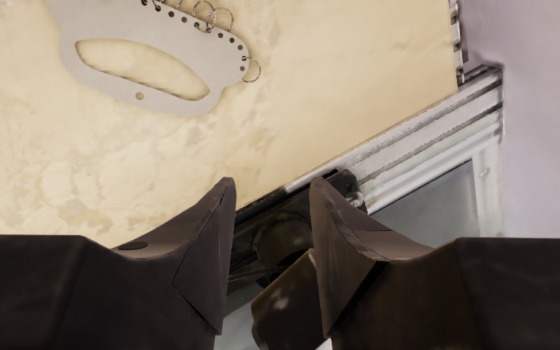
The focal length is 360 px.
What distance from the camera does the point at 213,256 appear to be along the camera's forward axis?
0.111m

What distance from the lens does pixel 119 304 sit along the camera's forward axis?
0.049 metres

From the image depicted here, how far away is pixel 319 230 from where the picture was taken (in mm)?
128

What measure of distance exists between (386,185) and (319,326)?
219 mm

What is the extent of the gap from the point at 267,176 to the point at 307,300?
5.83 inches

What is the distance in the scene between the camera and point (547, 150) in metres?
0.403

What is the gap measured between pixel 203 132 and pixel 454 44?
282 millimetres

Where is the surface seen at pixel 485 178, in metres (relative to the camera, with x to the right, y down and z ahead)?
(0.269, 0.004, 0.475)

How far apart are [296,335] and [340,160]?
0.193 meters

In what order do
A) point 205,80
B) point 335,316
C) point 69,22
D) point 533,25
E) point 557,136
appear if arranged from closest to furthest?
1. point 335,316
2. point 69,22
3. point 205,80
4. point 533,25
5. point 557,136

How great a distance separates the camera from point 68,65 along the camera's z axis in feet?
0.891

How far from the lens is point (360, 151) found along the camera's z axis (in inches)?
15.52

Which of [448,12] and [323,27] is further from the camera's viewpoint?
[448,12]

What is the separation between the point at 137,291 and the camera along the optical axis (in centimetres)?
5.5

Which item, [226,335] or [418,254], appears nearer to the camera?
[418,254]

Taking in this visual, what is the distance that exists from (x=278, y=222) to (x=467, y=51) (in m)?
0.311

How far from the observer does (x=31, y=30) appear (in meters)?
0.257

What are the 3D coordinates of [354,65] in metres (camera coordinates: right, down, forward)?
(0.071, -0.105, 0.349)

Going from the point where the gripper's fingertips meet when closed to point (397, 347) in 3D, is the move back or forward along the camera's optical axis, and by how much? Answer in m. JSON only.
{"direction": "back", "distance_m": 0.088}

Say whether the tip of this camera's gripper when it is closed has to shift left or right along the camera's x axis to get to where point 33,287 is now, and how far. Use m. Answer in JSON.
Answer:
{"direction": "left", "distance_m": 0.023}

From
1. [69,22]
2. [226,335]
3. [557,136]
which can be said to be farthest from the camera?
[226,335]

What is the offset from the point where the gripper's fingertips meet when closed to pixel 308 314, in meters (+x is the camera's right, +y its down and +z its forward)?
(0.022, 0.101, 0.110)

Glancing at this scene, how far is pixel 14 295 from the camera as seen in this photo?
0.119 feet

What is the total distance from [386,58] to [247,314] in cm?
33.6

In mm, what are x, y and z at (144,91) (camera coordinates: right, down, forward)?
(-110, -68, 296)

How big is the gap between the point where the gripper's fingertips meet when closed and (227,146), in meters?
0.205
